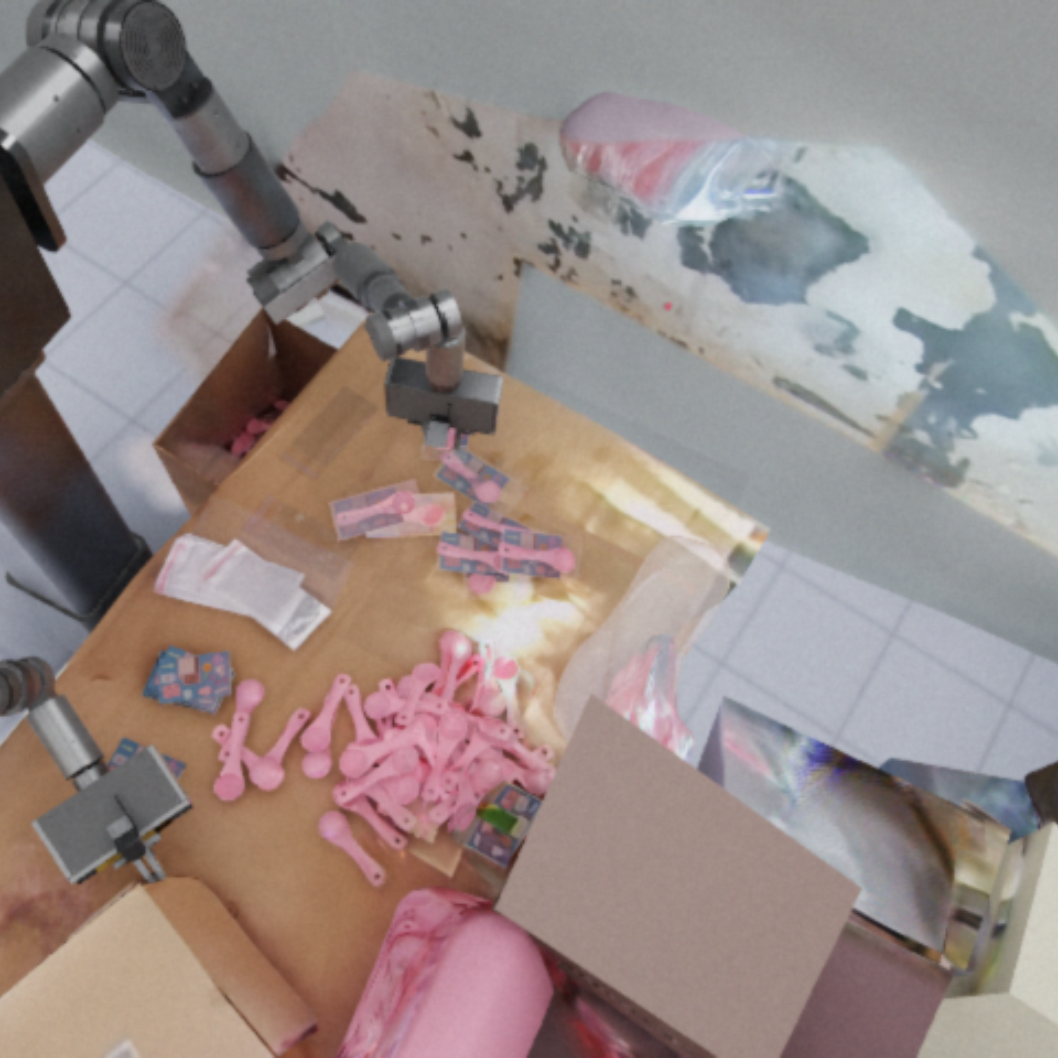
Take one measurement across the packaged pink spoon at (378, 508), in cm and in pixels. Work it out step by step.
True size ≈ 13.0 cm
Endpoints: (333, 522), (420, 497)
Size in pixels = √((420 - 333)² + (522 - 497)²) = 91 px
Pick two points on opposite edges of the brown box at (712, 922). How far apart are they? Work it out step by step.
True size ≈ 31.8 cm
Endpoints: (542, 802), (810, 991)
Size in pixels = √((810 - 542)² + (991 - 802)²) = 328 px
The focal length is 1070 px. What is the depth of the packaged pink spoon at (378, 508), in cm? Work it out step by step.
Distance = focal length · true size / size in pixels = 1070 · 13.0 / 91 = 152.9 cm
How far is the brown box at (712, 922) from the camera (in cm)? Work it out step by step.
Distance = focal length · true size / size in pixels = 1070 · 31.8 / 328 = 103.7 cm
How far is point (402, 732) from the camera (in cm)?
136.8
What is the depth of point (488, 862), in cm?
133.2
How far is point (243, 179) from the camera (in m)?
1.311
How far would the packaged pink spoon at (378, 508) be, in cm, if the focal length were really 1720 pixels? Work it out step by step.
Distance = focal length · true size / size in pixels = 1720 · 13.0 / 91 = 245.7 cm
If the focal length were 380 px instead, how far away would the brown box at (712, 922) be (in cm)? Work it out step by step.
Distance = focal length · true size / size in pixels = 380 · 31.8 / 328 = 36.8 cm
